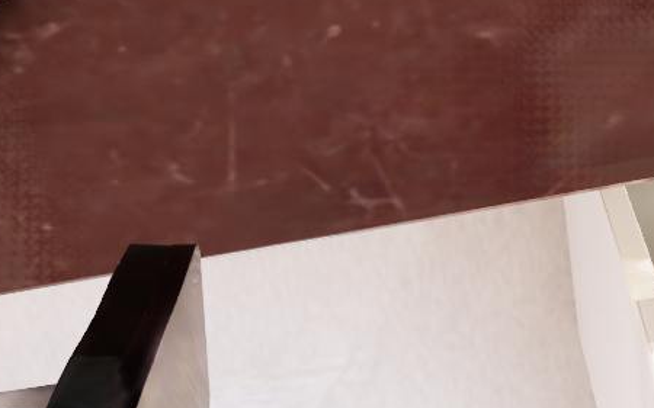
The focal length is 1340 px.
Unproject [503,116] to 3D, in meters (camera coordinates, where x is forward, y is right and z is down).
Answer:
(0.321, 0.042, -0.021)

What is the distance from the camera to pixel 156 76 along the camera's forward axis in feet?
1.041

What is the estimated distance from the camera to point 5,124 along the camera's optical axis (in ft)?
1.064

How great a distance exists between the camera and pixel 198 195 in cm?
33.3

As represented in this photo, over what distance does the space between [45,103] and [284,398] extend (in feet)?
3.501

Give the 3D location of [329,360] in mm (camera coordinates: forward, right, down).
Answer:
(1341, 2, 156)

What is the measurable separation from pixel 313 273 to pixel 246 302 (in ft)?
0.238

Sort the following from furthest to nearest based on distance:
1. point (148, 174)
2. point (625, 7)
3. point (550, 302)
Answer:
1. point (550, 302)
2. point (148, 174)
3. point (625, 7)

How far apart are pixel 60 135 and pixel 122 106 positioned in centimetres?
1.7

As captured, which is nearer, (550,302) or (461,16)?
(461,16)

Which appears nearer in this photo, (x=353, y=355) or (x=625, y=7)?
(x=625, y=7)

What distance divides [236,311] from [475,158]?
0.999m

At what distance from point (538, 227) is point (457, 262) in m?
0.085

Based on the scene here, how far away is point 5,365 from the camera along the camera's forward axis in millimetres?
1345

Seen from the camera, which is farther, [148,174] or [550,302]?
[550,302]

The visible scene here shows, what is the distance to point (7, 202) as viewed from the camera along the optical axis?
0.335 meters

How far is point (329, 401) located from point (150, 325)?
125.8 centimetres

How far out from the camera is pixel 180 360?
0.131 meters

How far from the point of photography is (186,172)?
1.083 ft

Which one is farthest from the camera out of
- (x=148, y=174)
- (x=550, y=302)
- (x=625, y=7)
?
(x=550, y=302)

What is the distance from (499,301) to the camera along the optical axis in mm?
1304

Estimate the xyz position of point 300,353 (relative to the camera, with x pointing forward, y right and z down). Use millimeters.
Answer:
(1337, -26, 148)

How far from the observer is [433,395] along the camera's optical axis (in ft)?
4.472
